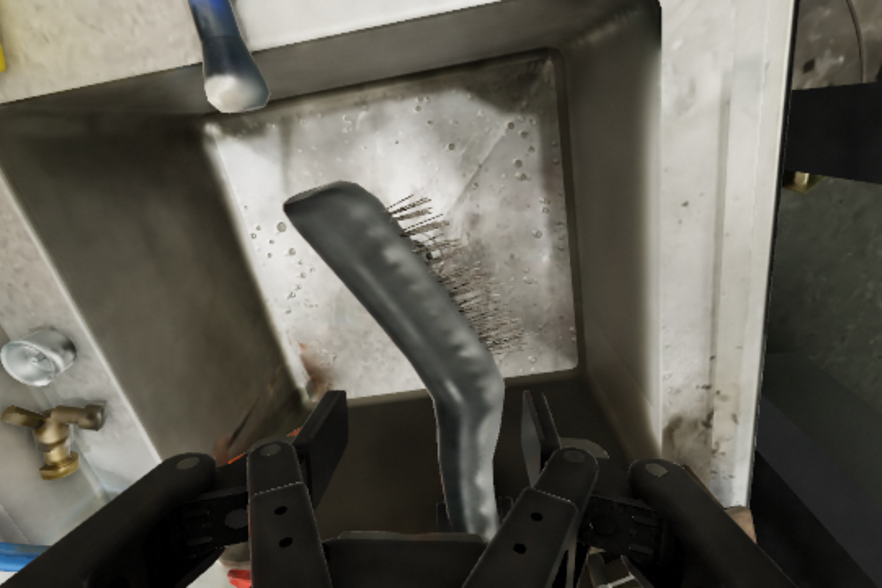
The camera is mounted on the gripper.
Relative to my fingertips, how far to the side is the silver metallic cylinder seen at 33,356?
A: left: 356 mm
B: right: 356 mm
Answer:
A
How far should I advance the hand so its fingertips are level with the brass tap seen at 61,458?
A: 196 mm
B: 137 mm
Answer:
A
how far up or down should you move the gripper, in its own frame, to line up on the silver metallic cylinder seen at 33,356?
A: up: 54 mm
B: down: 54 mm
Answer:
B
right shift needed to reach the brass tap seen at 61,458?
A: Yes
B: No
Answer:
B
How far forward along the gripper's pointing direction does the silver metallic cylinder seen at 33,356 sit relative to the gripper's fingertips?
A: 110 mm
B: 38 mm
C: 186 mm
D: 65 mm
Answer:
C
